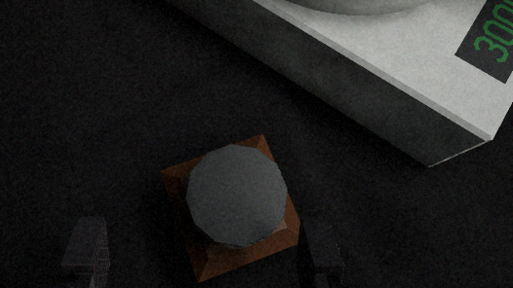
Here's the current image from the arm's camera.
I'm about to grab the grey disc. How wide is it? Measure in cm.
3.4 centimeters
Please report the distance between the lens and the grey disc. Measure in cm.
16.3 centimeters
